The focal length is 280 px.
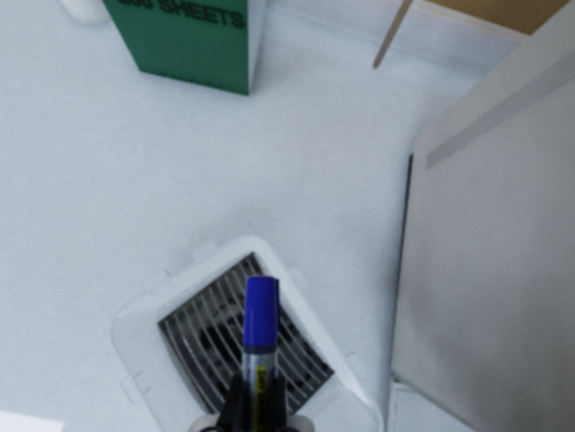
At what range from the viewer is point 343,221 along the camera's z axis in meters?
0.29

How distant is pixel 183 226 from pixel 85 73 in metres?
0.19

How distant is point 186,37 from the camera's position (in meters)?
0.24

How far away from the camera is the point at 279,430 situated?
4.15 inches

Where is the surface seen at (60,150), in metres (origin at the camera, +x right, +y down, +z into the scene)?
(-0.219, -0.062, 0.269)

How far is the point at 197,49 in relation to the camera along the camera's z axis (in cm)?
25.6

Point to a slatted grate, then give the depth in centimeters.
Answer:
(223, 348), 24.4 centimeters

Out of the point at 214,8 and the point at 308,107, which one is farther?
the point at 308,107

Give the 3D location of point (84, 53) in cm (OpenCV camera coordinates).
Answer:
(-21.2, -16.8, 29.5)

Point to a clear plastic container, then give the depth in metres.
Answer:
(136, 354), 0.185 metres

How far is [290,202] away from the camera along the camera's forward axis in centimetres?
28.7

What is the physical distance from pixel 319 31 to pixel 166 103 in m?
0.20

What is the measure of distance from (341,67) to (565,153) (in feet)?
0.83

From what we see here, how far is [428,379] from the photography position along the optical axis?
0.655 feet

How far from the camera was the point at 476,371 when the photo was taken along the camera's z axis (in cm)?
16.2

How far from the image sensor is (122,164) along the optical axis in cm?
27.4

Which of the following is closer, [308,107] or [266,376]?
[266,376]

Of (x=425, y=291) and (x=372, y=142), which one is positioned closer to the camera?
(x=425, y=291)

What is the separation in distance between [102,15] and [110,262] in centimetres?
26.1
